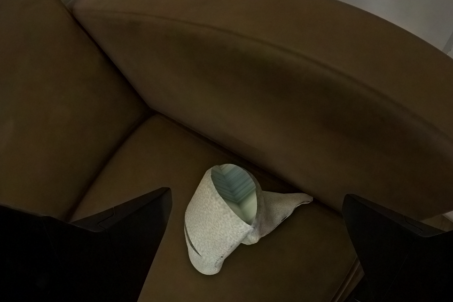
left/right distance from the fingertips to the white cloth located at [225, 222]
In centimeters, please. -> left: 2.6 cm
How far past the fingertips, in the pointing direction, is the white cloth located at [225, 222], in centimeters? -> about 9.6 cm
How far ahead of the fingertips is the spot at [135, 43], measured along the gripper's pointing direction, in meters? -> about 0.182 m
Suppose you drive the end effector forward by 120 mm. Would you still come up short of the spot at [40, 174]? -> yep
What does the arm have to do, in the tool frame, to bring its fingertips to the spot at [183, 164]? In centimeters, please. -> left: 11.5 cm; down: 8.3 cm; forward: 27.7 cm
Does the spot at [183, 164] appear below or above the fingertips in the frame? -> above
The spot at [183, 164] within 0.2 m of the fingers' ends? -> nope
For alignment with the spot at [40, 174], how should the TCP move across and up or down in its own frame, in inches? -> left: 15.2 in; down: 2.9 in
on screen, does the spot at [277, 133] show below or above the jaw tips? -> above
